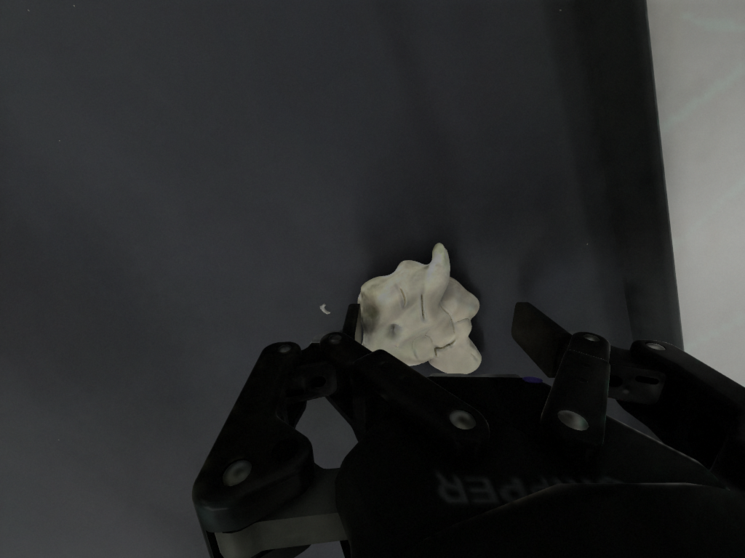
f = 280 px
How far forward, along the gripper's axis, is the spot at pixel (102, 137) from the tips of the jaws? 9 millimeters
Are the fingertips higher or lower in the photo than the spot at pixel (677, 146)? Lower
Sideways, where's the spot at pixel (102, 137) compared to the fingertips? 181 millimeters to the left
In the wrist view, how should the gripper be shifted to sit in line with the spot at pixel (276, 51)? 84 millimeters to the left; 133 millimeters up
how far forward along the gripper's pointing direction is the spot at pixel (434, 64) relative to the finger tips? 13 millimeters
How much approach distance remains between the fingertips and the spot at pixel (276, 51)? 11 millimeters
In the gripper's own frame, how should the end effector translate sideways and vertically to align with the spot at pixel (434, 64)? 5 millimeters to the left; 128 millimeters up
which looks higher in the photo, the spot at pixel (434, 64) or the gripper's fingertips The spot at pixel (434, 64)
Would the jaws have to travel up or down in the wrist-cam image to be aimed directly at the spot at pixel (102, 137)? Up
